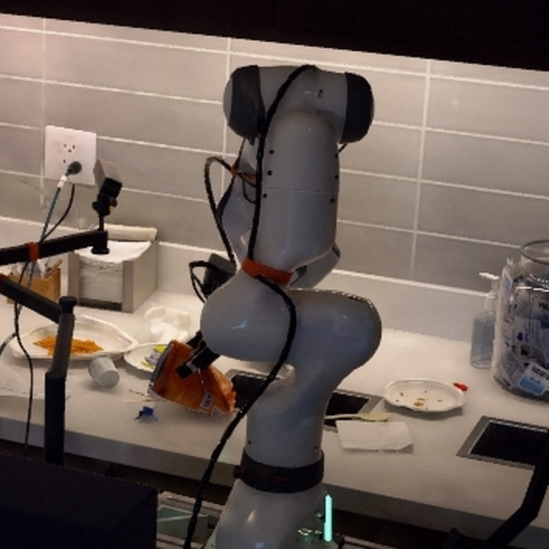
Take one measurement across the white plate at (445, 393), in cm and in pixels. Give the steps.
Actual size ≈ 14.9 cm
Edges: (381, 395), (464, 395)
Apparent size = 464 − 381 = 83 px
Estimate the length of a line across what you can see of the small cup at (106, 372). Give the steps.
Actual size ≈ 6.3 cm
Edges: (93, 359), (117, 383)
Apparent size = √((117 − 93)² + (383 − 359)²) = 34 px
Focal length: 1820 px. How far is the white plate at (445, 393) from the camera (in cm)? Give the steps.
Distance from the camera = focal length × actual size ÷ apparent size = 1820 × 14.9 ÷ 83 = 326.7 cm
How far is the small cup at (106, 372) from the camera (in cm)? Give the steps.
Distance from the camera = focal length × actual size ÷ apparent size = 1820 × 6.3 ÷ 34 = 337.2 cm
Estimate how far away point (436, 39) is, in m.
3.052
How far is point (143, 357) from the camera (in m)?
3.379
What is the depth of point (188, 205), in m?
3.701
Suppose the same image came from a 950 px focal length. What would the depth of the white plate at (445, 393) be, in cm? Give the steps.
Distance from the camera = focal length × actual size ÷ apparent size = 950 × 14.9 ÷ 83 = 170.5 cm
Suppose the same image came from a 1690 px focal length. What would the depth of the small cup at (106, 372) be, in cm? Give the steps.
Distance from the camera = focal length × actual size ÷ apparent size = 1690 × 6.3 ÷ 34 = 313.1 cm
